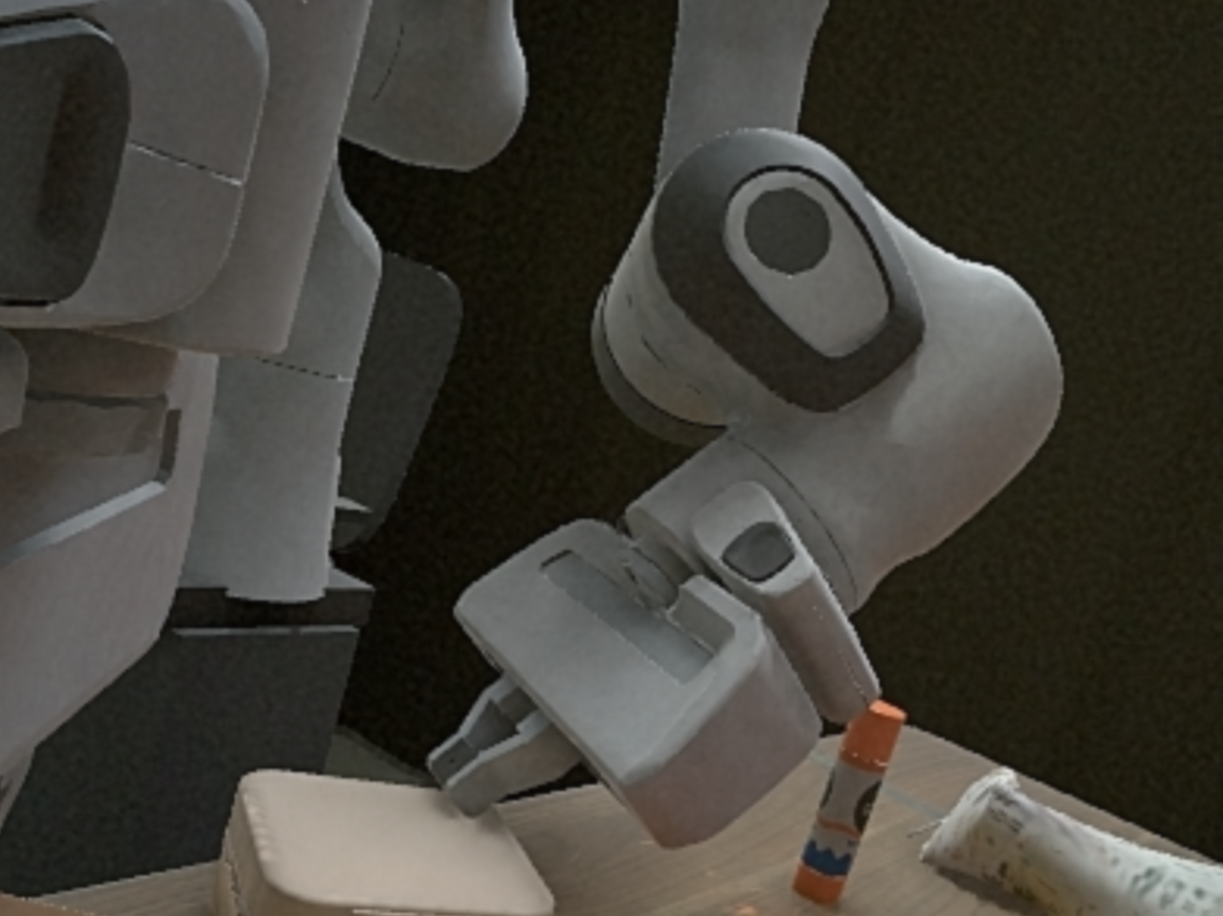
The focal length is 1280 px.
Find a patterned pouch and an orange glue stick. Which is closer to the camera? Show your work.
Patterned pouch: at (1021, 842), depth ≈ 71.4 cm
Orange glue stick: at (830, 830), depth ≈ 63.3 cm
Compare the depths: 63.3 < 71.4
Closer: orange glue stick
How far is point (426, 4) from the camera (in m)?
0.73
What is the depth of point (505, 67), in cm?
78.4
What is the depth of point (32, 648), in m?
0.18
